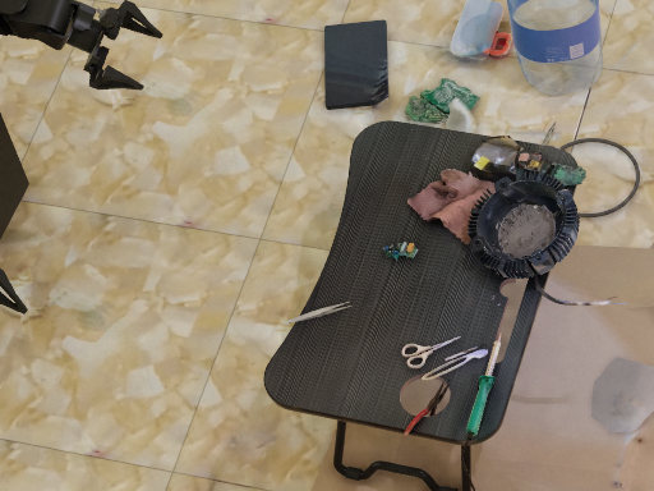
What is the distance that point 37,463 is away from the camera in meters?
4.061

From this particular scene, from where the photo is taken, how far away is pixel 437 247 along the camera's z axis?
388.9 centimetres

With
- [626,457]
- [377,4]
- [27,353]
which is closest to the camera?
[626,457]

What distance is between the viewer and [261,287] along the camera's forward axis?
4210 millimetres

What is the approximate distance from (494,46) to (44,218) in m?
0.903

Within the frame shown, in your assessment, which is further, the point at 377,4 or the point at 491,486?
the point at 377,4

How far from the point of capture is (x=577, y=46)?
13.910 ft

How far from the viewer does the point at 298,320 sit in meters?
3.841

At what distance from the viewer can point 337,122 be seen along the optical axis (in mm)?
4406

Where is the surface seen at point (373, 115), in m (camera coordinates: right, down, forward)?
(0.087, -0.242, 4.402)

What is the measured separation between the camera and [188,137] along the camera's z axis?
14.557 ft

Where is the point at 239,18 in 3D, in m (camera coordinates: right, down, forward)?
(-0.170, -0.441, 4.594)

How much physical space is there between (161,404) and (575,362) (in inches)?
28.27

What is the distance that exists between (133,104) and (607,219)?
37.39 inches

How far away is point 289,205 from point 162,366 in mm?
397

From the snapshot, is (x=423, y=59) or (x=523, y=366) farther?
(x=423, y=59)

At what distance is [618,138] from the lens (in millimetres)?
4287

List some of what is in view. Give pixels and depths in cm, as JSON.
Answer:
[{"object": "red handled pliers", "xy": [438, 397], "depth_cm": 371.4}, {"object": "small cream handled scissors", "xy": [422, 349], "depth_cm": 377.0}, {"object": "black finned round housing", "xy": [507, 225], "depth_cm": 386.0}]
